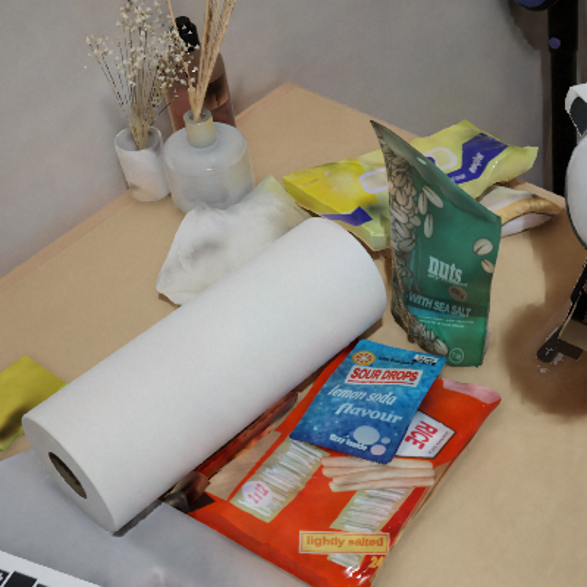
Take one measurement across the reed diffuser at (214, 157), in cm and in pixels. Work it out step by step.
Real size ≈ 8.3 cm
Edges: (164, 168), (249, 151)
Size in the image = √((249 - 164)² + (168 - 151)²) = 87 px
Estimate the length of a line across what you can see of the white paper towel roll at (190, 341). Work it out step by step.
Real size ≈ 28.8 cm
Edges: (41, 462), (336, 224)
Size in the image = √((336 - 41)² + (462 - 224)²) = 379 px
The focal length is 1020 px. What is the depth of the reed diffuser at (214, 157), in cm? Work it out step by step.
Depth = focal length · real size / size in the image = 1020 · 8.3 / 87 = 97.3 cm
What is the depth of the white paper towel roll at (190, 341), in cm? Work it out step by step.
Depth = focal length · real size / size in the image = 1020 · 28.8 / 379 = 77.5 cm
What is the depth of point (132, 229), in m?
1.003
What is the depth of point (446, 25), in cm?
145.3
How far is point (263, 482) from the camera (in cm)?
76.3
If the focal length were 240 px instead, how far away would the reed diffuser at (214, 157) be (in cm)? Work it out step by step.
Depth = focal length · real size / size in the image = 240 · 8.3 / 87 = 22.9 cm
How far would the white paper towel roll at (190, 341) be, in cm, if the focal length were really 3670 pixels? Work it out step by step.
Depth = focal length · real size / size in the image = 3670 · 28.8 / 379 = 278.9 cm
